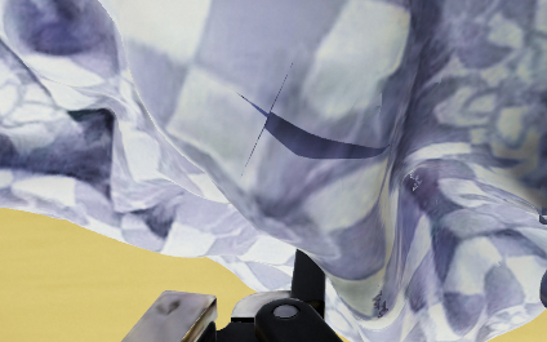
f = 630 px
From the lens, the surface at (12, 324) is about thirty-seven centimetres away.
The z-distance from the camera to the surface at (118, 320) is thirty-three centimetres.
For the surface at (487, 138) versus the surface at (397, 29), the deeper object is the surface at (487, 138).
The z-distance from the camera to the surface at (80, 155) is eighteen centimetres.
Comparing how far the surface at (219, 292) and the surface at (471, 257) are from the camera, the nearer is the surface at (471, 257).
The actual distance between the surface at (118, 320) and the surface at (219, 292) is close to seven centimetres.
